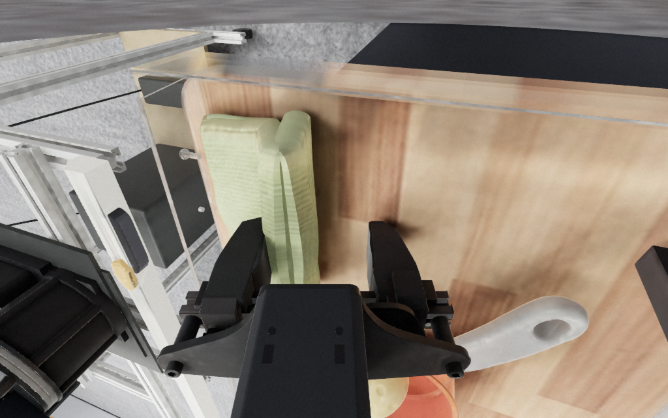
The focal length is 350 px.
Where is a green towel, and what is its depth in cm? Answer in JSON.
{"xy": [242, 172], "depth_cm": 16.0}
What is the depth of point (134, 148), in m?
1.107
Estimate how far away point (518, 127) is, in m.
0.121
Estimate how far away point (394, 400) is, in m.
0.190
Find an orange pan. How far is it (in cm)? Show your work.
Position in the image: (497, 339)
Edges: (513, 309), (530, 355)
Span in pixels = √((530 - 513)² + (355 - 309)²) = 49 px
True span ≈ 1.9 cm
Depth = focal length × true span / span in pixels = 350 × 1.9 / 49 = 13.6 cm
